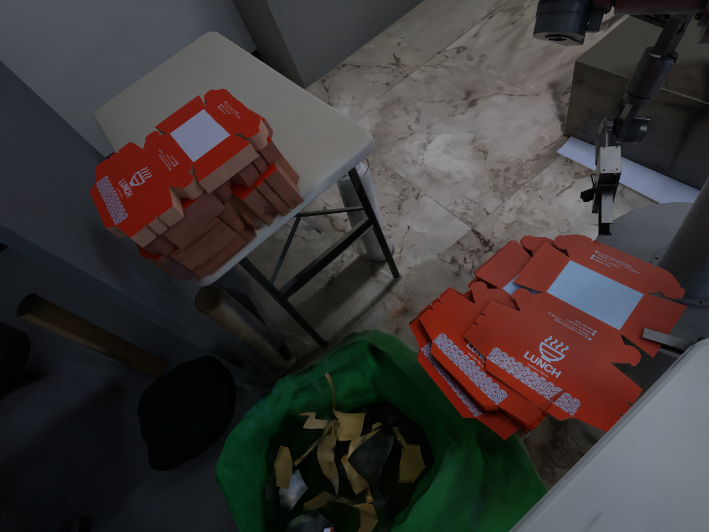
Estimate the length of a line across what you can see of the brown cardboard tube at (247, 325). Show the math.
Physical size ≈ 9.0 cm
Opposite edges: (237, 337), (255, 317)
Apparent size = √((255 - 237)² + (337 - 317)²) = 27 px
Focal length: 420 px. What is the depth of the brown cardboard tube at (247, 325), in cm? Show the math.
Distance = focal length × physical size / apparent size = 420 × 9.0 / 27 = 140.0 cm
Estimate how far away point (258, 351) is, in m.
1.511
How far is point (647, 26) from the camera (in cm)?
157.7
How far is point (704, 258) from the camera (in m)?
0.970
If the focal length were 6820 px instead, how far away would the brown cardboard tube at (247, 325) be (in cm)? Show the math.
Distance = focal length × physical size / apparent size = 6820 × 9.0 / 27 = 2273.3 cm
